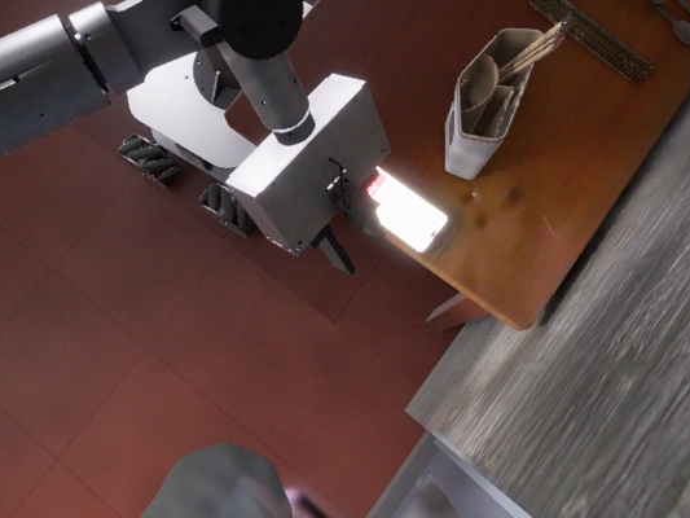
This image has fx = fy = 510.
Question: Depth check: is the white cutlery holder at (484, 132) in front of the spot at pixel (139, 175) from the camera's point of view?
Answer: yes

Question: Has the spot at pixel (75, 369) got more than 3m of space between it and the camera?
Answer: no

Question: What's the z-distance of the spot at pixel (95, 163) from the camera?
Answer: roughly 1.643m

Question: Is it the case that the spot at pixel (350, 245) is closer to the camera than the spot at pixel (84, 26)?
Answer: no

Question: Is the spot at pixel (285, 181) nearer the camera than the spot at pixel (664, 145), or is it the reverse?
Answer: the spot at pixel (285, 181)

